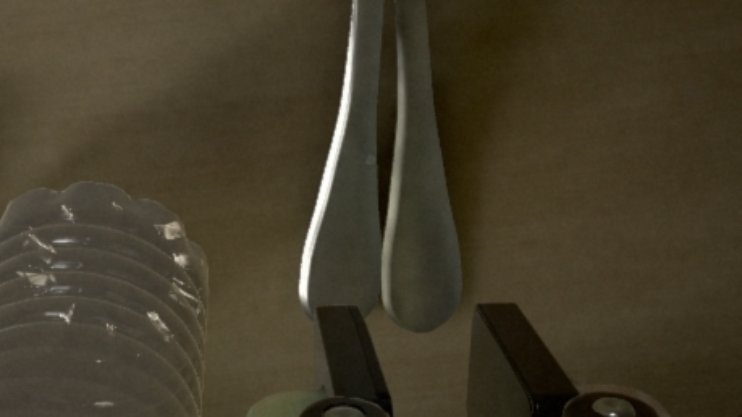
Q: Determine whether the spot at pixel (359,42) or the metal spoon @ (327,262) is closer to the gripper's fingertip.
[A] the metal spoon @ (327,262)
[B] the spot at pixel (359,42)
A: B
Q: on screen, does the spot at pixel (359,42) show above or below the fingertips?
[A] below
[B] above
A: B
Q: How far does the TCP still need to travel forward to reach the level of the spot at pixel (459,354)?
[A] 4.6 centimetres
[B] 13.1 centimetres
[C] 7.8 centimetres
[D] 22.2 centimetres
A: B
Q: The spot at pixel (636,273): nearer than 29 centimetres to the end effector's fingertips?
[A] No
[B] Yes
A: B
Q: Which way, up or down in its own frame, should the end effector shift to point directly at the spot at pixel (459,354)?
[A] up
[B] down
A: B
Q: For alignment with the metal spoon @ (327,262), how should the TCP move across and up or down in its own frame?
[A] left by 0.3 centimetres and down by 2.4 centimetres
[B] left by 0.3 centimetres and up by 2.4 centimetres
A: A
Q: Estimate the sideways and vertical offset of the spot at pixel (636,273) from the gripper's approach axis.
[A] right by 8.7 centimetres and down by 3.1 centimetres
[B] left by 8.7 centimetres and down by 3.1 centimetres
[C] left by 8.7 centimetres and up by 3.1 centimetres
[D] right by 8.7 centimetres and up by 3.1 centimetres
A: A
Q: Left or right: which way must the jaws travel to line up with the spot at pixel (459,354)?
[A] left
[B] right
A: B
